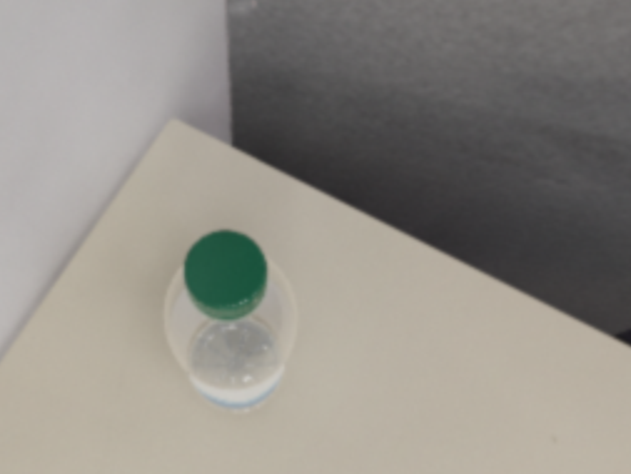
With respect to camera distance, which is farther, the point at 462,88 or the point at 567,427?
the point at 462,88

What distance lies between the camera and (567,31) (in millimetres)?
465

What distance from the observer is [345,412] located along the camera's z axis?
43.7 cm

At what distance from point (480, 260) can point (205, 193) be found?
1.643 ft

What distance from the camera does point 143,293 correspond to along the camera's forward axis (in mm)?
449

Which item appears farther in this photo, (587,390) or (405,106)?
(405,106)

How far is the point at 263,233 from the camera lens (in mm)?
473

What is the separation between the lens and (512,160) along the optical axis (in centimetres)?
63.6

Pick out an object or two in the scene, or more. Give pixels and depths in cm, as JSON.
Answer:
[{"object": "green bottle cap", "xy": [235, 290], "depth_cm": 22.6}, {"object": "clear water bottle", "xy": [263, 348], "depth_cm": 26.5}]

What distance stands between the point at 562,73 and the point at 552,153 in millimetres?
117

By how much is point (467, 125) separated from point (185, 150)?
255mm

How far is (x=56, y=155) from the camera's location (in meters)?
0.36

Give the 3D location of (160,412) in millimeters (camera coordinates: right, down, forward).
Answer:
(-104, 117, 423)

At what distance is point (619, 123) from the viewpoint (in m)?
0.55

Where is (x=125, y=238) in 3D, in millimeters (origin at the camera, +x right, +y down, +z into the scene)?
(-141, 1, 461)

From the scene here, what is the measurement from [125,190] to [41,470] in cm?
20.4

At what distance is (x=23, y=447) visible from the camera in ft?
1.33

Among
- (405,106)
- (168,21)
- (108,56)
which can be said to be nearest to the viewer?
(108,56)
